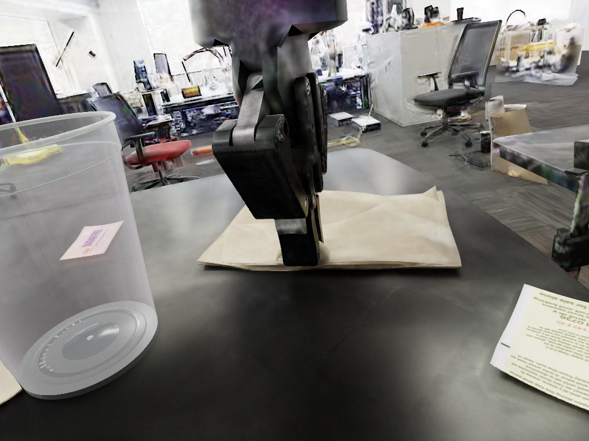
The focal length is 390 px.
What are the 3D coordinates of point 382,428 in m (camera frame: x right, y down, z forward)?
(0.032, 0.076, 0.141)

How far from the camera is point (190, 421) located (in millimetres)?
155

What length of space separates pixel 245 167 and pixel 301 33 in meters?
0.063

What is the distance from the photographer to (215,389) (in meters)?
0.168

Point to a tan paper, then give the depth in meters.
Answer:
(216, 248), 0.275 meters

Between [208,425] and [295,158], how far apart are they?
126 mm

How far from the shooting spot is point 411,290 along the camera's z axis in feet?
0.693

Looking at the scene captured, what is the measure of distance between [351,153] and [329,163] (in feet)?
0.129

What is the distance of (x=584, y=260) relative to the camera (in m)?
0.374

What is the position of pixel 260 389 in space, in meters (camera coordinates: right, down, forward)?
(-0.014, 0.072, 0.164)

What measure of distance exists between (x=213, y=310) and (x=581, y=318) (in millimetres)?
179

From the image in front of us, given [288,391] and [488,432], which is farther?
[288,391]

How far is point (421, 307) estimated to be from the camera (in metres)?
0.197

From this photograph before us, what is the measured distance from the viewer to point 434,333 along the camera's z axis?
0.180m

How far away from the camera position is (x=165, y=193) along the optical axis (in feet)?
1.374

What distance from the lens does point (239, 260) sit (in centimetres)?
25.5

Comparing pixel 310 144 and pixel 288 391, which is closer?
pixel 288 391

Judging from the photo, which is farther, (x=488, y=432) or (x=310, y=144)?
(x=310, y=144)
